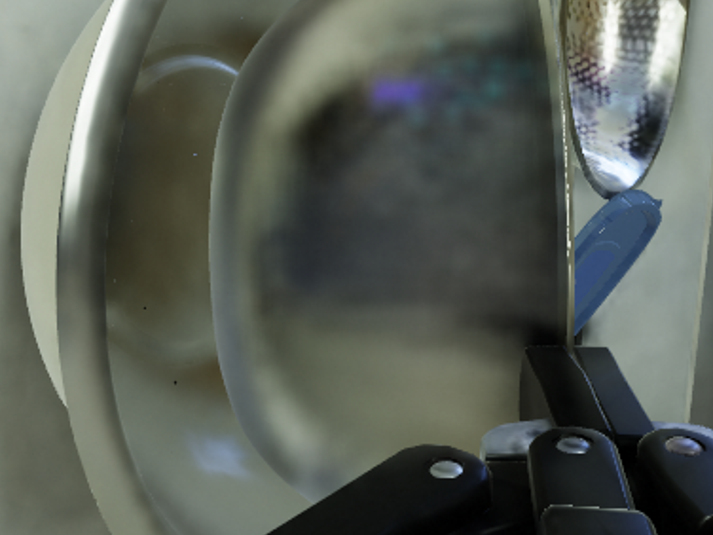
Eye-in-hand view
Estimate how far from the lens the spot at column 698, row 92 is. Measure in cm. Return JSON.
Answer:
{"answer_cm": 67.7}
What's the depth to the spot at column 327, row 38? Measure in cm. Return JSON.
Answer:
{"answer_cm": 19.8}
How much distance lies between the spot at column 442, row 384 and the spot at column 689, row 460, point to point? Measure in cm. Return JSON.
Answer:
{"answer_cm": 6.6}
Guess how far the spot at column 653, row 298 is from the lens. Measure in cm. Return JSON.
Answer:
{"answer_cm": 71.6}
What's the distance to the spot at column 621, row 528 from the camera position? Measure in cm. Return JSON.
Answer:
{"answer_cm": 9.5}
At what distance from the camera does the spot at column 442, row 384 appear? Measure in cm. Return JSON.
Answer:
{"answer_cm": 17.8}
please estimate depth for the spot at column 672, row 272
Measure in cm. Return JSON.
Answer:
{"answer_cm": 70.5}
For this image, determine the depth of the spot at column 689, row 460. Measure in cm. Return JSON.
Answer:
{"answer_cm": 11.7}
